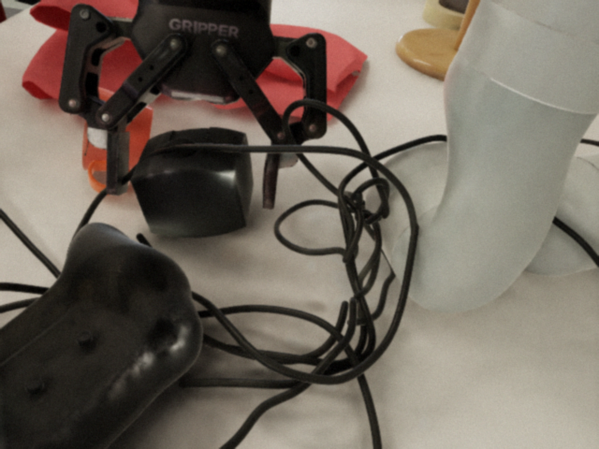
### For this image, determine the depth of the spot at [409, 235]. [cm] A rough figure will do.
26 cm

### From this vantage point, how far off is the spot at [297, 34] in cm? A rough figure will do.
52 cm

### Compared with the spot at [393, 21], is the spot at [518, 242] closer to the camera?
yes

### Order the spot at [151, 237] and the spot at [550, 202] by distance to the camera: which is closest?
the spot at [550, 202]

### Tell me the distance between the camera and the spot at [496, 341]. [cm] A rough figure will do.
27 cm

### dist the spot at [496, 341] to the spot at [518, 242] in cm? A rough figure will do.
6 cm

